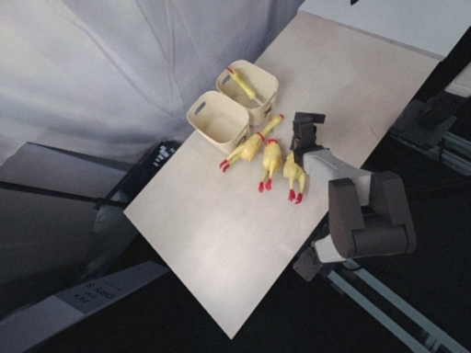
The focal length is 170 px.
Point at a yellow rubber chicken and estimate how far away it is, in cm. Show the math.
Location: (292, 172)
Edge pixels: (284, 177), (306, 177)
Apparent span = 306 − 284 = 22 px
Real span ≈ 8.4 cm
Depth = focal length × real span ÷ apparent span = 170 × 8.4 ÷ 22 = 64.9 cm
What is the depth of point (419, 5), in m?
0.78
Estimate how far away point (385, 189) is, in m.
0.24
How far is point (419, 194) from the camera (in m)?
0.46
